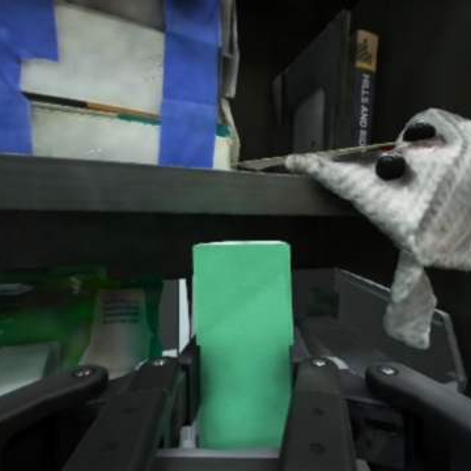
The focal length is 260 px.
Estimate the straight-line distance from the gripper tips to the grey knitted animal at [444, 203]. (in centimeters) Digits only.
13.6
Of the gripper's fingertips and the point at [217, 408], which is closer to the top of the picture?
the gripper's fingertips
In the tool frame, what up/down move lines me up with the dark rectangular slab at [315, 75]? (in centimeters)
29.7 up
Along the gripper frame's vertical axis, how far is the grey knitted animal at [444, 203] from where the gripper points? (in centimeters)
7.3 up
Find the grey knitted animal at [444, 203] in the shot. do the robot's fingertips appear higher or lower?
lower
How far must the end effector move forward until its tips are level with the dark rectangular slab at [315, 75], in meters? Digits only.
0.256
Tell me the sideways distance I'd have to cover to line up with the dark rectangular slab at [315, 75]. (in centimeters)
8.1 right
